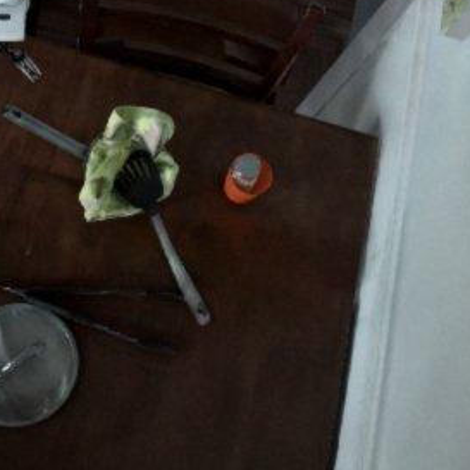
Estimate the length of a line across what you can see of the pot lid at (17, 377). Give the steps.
Physical span ≈ 19.3 cm
Endpoints: (17, 303), (17, 426)
Span in pixels = 426 - 303 = 123 px
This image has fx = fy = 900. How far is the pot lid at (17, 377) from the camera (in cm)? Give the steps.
Distance from the camera = focal length * physical span / span in pixels = 900 * 19.3 / 123 = 141.2 cm
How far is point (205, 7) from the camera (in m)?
1.627
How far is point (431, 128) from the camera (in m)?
1.534
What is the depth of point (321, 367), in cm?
155.5
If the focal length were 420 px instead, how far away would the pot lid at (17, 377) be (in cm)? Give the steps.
Distance from the camera = focal length * physical span / span in pixels = 420 * 19.3 / 123 = 65.9 cm
